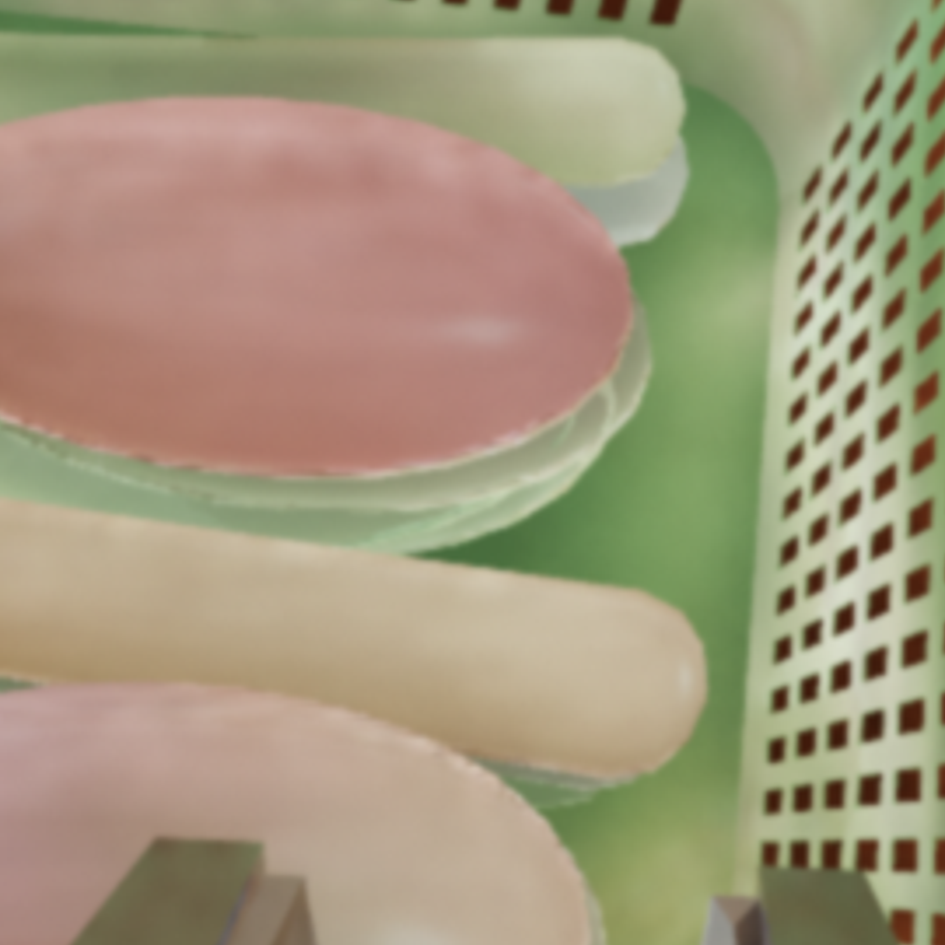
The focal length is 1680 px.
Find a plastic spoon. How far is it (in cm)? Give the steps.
Position in the image: (344, 260)
Edges: (78, 109), (78, 444)
Span in the image = 444 − 109 = 335 px
Actual span ≈ 2.5 cm
Distance from the camera = focal length × actual span ÷ span in the image = 1680 × 2.5 ÷ 335 = 12.5 cm
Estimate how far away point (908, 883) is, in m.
0.109
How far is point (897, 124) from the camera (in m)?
0.129
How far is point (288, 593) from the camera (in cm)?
11.6
